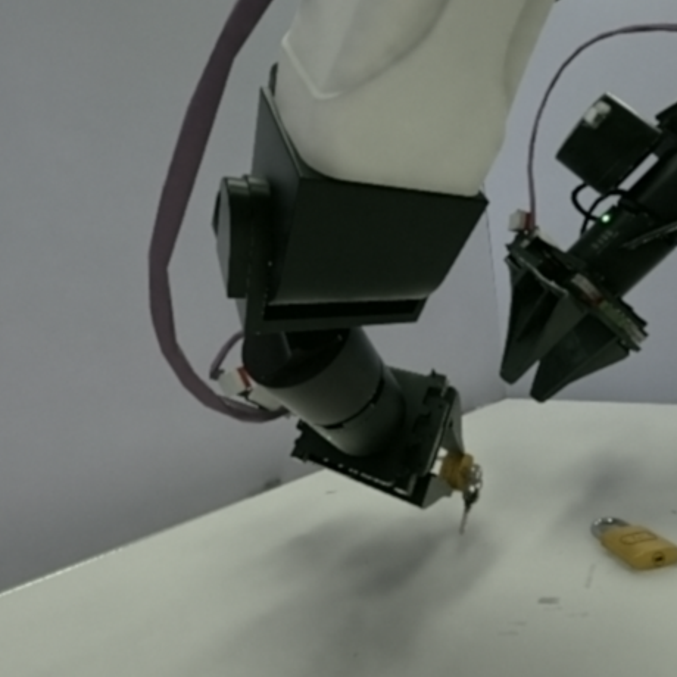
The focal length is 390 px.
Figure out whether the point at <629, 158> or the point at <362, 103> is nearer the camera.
The point at <362, 103>, it seems.

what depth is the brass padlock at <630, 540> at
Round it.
It's roughly 25 centimeters from the lens.

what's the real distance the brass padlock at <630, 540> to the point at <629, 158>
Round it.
roughly 27 centimeters

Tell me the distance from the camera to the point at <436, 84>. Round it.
Estimated at 9 centimeters.

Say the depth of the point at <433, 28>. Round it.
Its depth is about 8 centimeters.

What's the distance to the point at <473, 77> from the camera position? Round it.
Depth: 9 centimeters.

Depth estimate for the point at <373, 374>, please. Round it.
Somewhere near 20 centimeters.

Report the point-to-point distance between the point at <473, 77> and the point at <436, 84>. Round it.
Looks like 1 centimeter.

